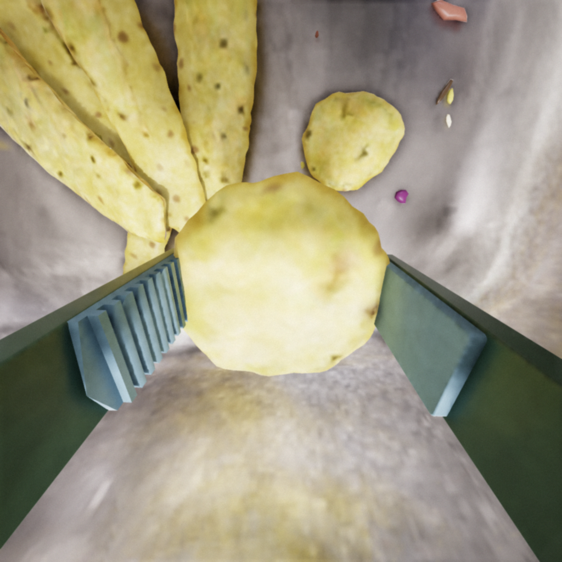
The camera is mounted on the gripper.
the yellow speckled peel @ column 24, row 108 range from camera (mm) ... 138
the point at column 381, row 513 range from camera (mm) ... 96
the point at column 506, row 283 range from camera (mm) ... 169
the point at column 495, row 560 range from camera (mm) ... 82
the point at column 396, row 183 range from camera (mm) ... 173
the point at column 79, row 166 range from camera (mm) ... 149
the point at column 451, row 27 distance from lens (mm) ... 142
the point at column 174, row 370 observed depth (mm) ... 184
